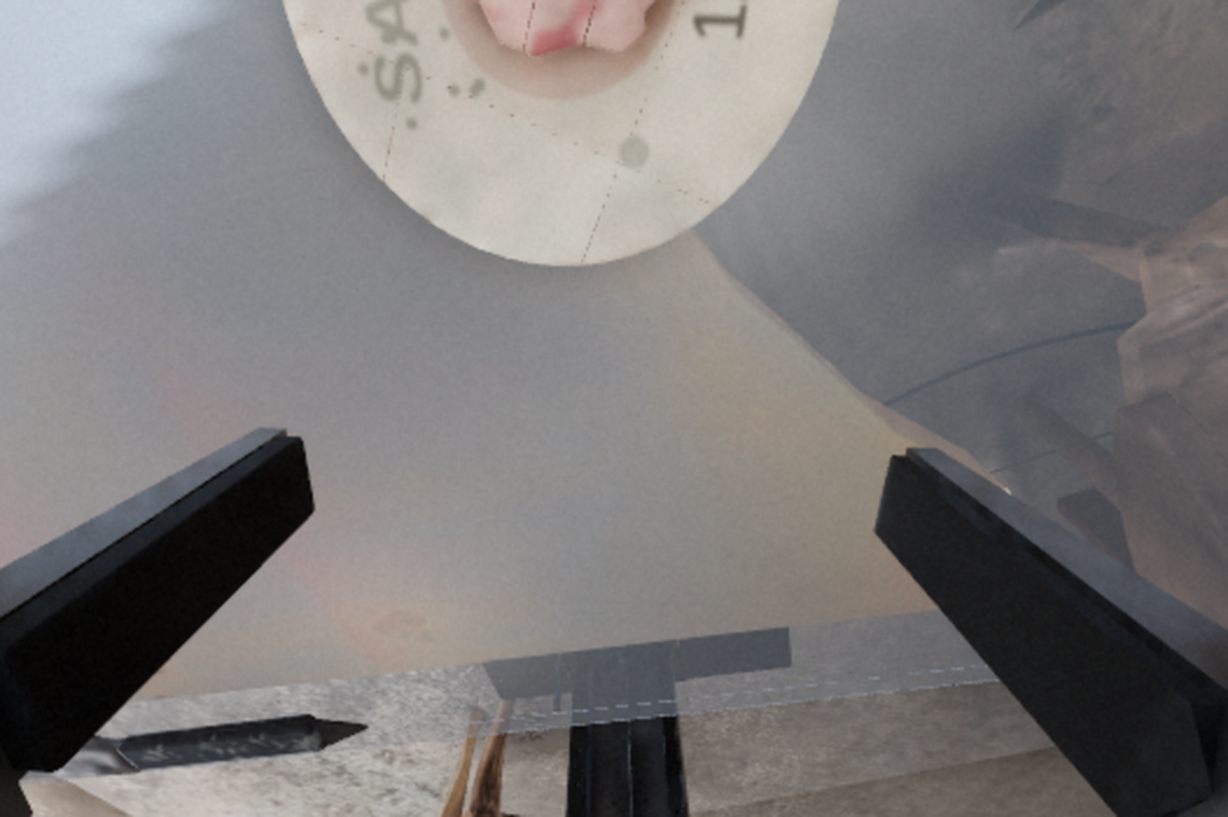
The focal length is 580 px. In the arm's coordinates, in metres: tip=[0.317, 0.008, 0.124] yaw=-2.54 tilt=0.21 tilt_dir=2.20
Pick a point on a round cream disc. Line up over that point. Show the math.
Round cream disc: pixel (377, 15)
Going straight down, the gripper lands at: (595, 327)
Error right in the image ≈ -0.038 m
Error up in the image ≈ 0.058 m
Image right, in the arm's axes = (cos(yaw), sin(yaw)) = (cos(-2.54), sin(-2.54)) = (-0.824, -0.566)
Image up, in the arm's axes = (-sin(yaw), cos(yaw)) = (0.566, -0.824)
Move = error right * image right + error up * image up = -0.038 * (-0.824, -0.566) + 0.058 * (0.566, -0.824) = (0.064, -0.026) m
New position = tip + move = (0.317, 0.008) + (0.064, -0.026) = (0.381, -0.018) m
Distance to move = sqrt(0.064^2 + (-0.026)^2) = 0.069 m
Lined up before moving (within 0.02 m)? 0.069 >= 0.02, so no
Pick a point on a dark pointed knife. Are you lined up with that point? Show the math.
Dark pointed knife: pixel (323, 731)
Going straight down, the gripper lands at: (595, 327)
Error right in the image ≈ -0.100 m
Error up in the image ≈ -0.164 m
Image right, in the arm's axes = (cos(yaw), sin(yaw)) = (cos(-2.54), sin(-2.54)) = (-0.824, -0.566)
Image up, in the arm's axes = (-sin(yaw), cos(yaw)) = (0.566, -0.824)
Move = error right * image right + error up * image up = -0.100 * (-0.824, -0.566) + (-0.164) * (0.566, -0.824) = (-0.010, 0.192) m
New position = tip + move = (0.317, 0.008) + (-0.010, 0.192) = (0.307, 0.200) m
Distance to move = sqrt((-0.010)^2 + 0.192^2) = 0.192 m
Lined up (within 0.02 m)? 0.192 >= 0.02, so no
